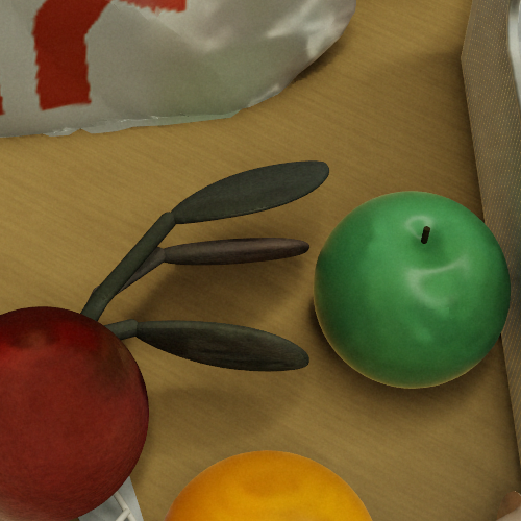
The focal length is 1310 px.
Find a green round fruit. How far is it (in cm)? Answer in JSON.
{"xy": [436, 259], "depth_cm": 49.0}
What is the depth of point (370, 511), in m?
0.506
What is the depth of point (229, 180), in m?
0.534
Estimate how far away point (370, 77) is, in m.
0.651
